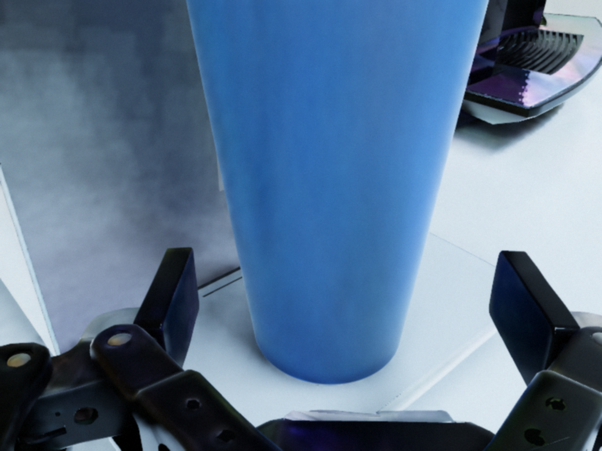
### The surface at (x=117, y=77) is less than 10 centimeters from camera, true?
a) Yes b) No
b

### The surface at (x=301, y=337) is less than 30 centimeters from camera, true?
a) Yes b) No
a

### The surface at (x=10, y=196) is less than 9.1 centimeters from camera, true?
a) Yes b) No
b

